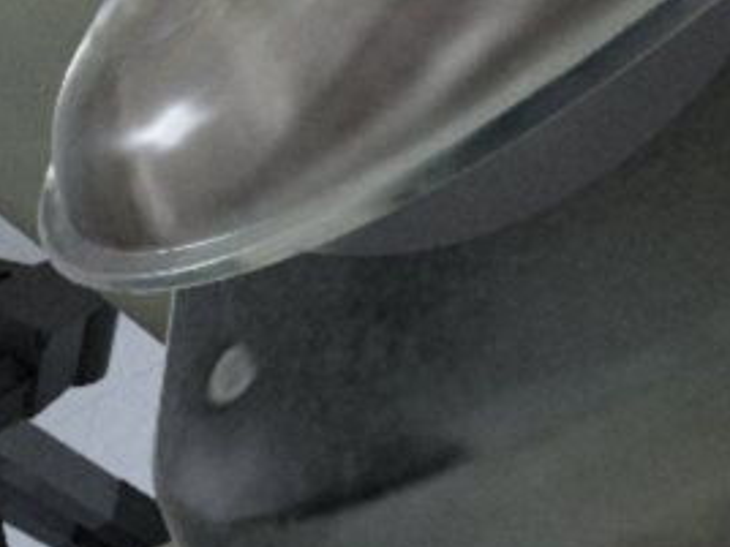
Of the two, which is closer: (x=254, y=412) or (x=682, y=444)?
(x=682, y=444)

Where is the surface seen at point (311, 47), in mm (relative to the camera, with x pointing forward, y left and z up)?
(132, 10, 41)

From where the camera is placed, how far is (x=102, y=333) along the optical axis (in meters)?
0.707

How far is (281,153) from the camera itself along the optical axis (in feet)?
0.448

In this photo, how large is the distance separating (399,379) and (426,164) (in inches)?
4.21

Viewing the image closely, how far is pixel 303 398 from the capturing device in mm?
233

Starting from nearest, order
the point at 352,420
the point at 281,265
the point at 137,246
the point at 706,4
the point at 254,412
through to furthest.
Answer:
the point at 706,4
the point at 137,246
the point at 352,420
the point at 254,412
the point at 281,265

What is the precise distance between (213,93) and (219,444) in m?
0.137

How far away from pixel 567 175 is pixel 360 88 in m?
0.076

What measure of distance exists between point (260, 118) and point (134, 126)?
1.60 inches

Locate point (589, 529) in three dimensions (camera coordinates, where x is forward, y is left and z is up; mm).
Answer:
(196, -55, -63)

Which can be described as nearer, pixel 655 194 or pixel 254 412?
pixel 655 194

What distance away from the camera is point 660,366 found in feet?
0.593

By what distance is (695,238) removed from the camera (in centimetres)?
19.1

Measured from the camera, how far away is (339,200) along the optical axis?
0.133 metres

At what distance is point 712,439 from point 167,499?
0.537 feet

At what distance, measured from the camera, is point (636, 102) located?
17.0 cm

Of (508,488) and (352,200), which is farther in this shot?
(508,488)

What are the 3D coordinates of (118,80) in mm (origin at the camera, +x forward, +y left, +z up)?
(176, 62, 49)

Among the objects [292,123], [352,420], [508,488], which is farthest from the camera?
[352,420]

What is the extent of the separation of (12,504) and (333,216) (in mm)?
1154

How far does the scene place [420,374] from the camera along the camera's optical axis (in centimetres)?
21.3

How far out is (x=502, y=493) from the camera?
194mm
